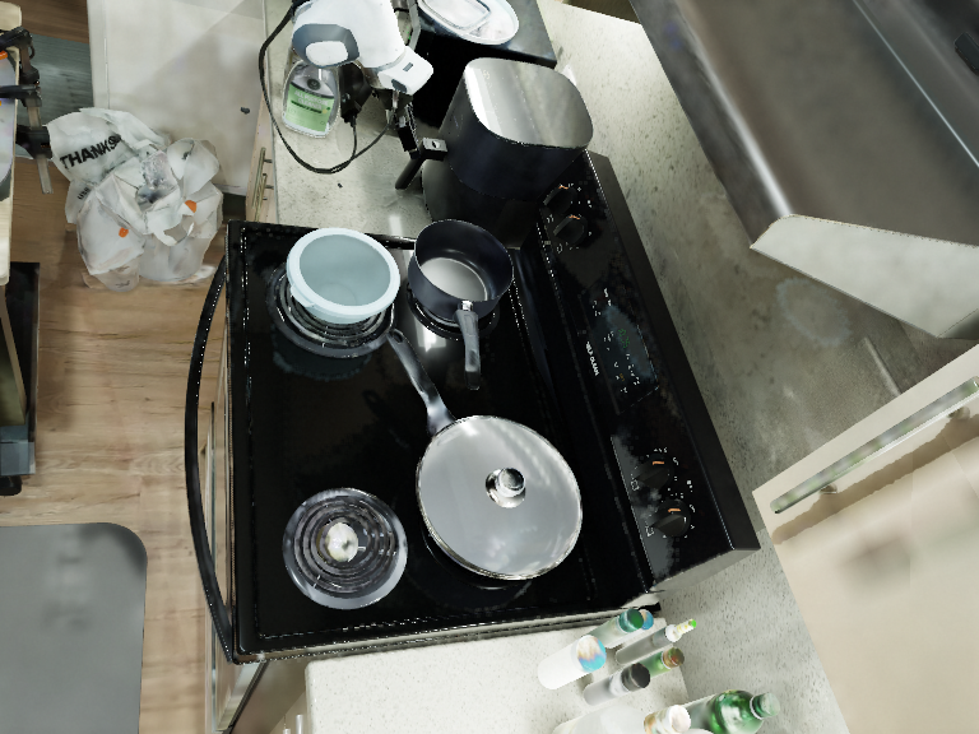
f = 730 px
Question: Length of the straight line joining the dark saucepan at (448, 269) and the white container at (581, 659)? A rough figure will do. Write numbers in words.
Answer: Seventy-six centimetres

Question: The lid at (519, 484) width? A rough figure will do. Write numbers in words.
Answer: Twenty-seven centimetres

Question: Please work out how wide the light blue round kitchenware at (361, 261) is. A rough figure will do. Write numbers in words.
Answer: Eighteen centimetres

Question: Checking: how far is the plastic bag at (140, 228) from my camera right now? A rough figure will do. Write numbers in words.
Answer: One hundred ninety-eight centimetres

Question: What distance is the lid at (519, 484) from the camera at? A rough figure will do. Write numbers in words.
Answer: One hundred ten centimetres

